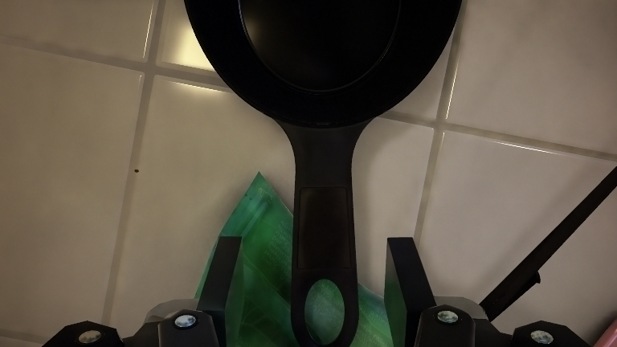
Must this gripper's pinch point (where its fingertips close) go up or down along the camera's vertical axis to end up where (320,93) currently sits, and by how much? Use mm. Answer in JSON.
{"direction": "up", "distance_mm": 58}

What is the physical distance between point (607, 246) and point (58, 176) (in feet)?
0.703

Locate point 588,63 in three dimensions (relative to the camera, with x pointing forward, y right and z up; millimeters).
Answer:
(232, 107, 42)

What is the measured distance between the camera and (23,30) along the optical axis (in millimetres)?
231

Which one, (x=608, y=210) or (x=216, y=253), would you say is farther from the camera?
(x=608, y=210)

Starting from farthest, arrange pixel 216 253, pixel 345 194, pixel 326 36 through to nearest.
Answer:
1. pixel 326 36
2. pixel 345 194
3. pixel 216 253

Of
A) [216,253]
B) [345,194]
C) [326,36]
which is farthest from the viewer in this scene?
[326,36]

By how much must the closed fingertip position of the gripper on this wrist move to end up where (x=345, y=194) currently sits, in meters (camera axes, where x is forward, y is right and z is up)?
(0.012, 0.010, 0.021)

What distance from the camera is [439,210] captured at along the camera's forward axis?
0.771 ft

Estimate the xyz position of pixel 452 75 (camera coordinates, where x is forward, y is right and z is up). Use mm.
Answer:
(233, 55, 38)

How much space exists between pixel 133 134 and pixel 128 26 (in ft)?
0.134

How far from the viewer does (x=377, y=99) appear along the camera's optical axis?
0.198 metres

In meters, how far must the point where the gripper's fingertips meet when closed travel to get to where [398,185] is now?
0.070

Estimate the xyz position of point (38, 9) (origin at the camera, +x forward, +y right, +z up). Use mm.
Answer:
(230, -102, 62)

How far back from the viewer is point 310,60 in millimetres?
229

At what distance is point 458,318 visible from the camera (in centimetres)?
12.9

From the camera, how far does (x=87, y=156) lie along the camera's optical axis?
0.233m

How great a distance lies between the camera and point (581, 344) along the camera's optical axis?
0.401 feet

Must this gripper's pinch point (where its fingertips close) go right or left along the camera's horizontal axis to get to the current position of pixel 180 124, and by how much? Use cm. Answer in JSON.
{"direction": "left", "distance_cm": 5.0}

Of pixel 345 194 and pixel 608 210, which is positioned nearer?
pixel 345 194

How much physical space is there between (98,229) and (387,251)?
0.122 meters

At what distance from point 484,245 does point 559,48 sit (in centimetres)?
8.1

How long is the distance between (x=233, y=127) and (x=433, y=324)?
0.422ft

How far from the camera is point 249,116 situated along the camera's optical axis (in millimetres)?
233

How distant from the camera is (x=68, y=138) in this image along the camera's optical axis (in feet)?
0.764

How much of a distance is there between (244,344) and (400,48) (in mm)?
116

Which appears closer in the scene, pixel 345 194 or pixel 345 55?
pixel 345 194
